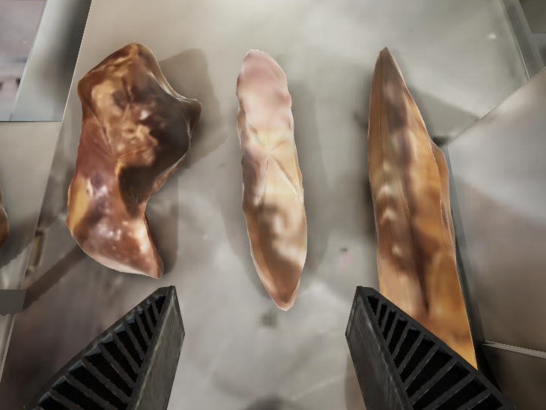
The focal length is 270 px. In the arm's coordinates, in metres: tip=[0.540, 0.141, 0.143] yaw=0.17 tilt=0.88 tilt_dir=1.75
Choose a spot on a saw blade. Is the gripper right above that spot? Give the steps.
Saw blade: pixel (7, 301)
Going straight down, the gripper lands at: (272, 295)
Offset right in the image ≈ -0.166 m
Offset up in the image ≈ -0.004 m
Image right, in the arm's axes = (cos(yaw), sin(yaw)) = (cos(0.17), sin(0.17)) = (0.986, 0.169)
Image up, in the arm's axes = (-sin(yaw), cos(yaw)) = (-0.169, 0.986)
Move = offset right × image right + offset up × image up = -0.166 × (0.986, 0.169) + (-0.004) × (-0.169, 0.986) = (-0.163, -0.032) m
New position = tip + move = (0.540, 0.141) + (-0.163, -0.032) = (0.377, 0.109) m
Distance to move = √((-0.163)² + (-0.032)²) = 0.166 m
Lined up (within 0.02 m)? 0.166 ≥ 0.02, so no
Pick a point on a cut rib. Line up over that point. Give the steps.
Cut rib: pixel (272, 137)
Going straight down, the gripper lands at: (272, 295)
Offset right in the image ≈ 0.001 m
Offset up in the image ≈ 0.102 m
Image right, in the arm's axes = (cos(yaw), sin(yaw)) = (cos(0.17), sin(0.17)) = (0.986, 0.169)
Image up, in the arm's axes = (-sin(yaw), cos(yaw)) = (-0.169, 0.986)
Move = offset right × image right + offset up × image up = 0.001 × (0.986, 0.169) + 0.102 × (-0.169, 0.986) = (-0.016, 0.101) m
New position = tip + move = (0.540, 0.141) + (-0.016, 0.101) = (0.524, 0.242) m
Distance to move = √((-0.016)² + 0.101²) = 0.102 m
Lined up before moving (within 0.02 m)? 0.102 ≥ 0.02, so no
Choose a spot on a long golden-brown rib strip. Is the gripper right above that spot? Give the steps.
Long golden-brown rib strip: pixel (402, 245)
Going straight down, the gripper lands at: (272, 295)
Offset right in the image ≈ 0.080 m
Offset up in the image ≈ 0.029 m
Image right, in the arm's axes = (cos(yaw), sin(yaw)) = (cos(0.17), sin(0.17)) = (0.986, 0.169)
Image up, in the arm's axes = (-sin(yaw), cos(yaw)) = (-0.169, 0.986)
Move = offset right × image right + offset up × image up = 0.080 × (0.986, 0.169) + 0.029 × (-0.169, 0.986) = (0.074, 0.042) m
New position = tip + move = (0.540, 0.141) + (0.074, 0.042) = (0.614, 0.183) m
Distance to move = √(0.074² + 0.042²) = 0.085 m
Lined up (within 0.02 m)? 0.085 ≥ 0.02, so no
